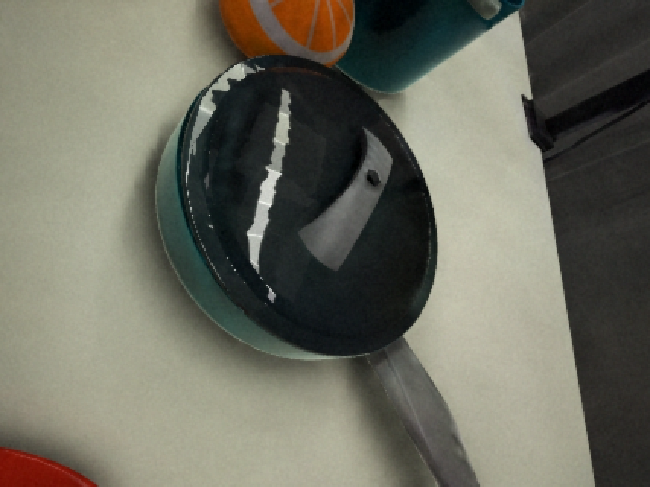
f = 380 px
the surface at (20, 137) distance to camera	11.5 centimetres.
nearer item, the surface at (439, 314) vs the teal frying pan seen at (183, 244)	The teal frying pan seen at (183, 244).
depth difference (the surface at (571, 355) farther than the surface at (274, 436))	16.7 centimetres.
shallower of the surface at (422, 370) and the surface at (156, 268)	The surface at (156, 268).
range the surface at (20, 137) to the teal frying pan seen at (183, 244)	5.5 centimetres.
the surface at (29, 235) range from camera	10.9 centimetres.
